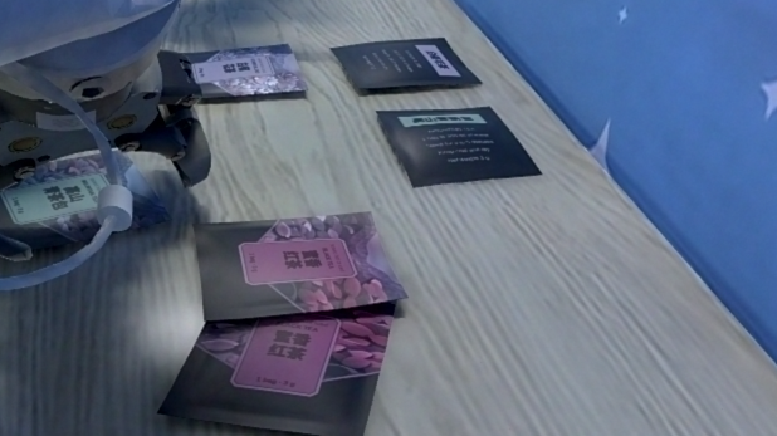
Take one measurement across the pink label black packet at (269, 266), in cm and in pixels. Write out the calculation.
Actual size ≈ 8.7 cm
Edges: (200, 273), (385, 257)
Apparent size = √((385 - 200)² + (273 - 257)²) = 186 px
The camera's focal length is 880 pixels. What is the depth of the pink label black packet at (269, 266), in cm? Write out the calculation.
Depth = focal length · actual size / apparent size = 880 · 8.7 / 186 = 41.2 cm
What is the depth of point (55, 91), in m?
0.247
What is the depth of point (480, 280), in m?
0.431
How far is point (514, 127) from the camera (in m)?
0.565
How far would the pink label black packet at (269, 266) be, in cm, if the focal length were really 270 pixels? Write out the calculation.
Depth = focal length · actual size / apparent size = 270 · 8.7 / 186 = 12.6 cm
